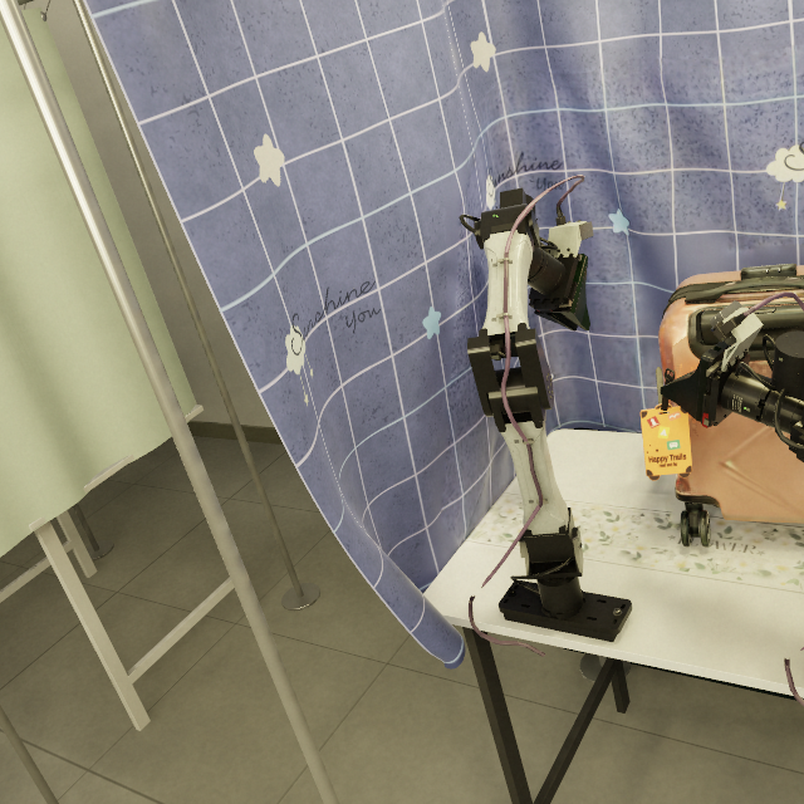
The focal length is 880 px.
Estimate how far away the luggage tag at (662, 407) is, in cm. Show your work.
Physical size ~ 15.9 cm
Edge pixels: (659, 366), (669, 474)
Apparent size = sqrt((669 - 659)**2 + (474 - 366)**2) = 108 px
Depth = focal length * physical size / apparent size = 880 * 15.9 / 108 = 129.6 cm
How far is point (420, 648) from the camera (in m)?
2.491
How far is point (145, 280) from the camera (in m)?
2.360
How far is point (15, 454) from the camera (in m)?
2.055
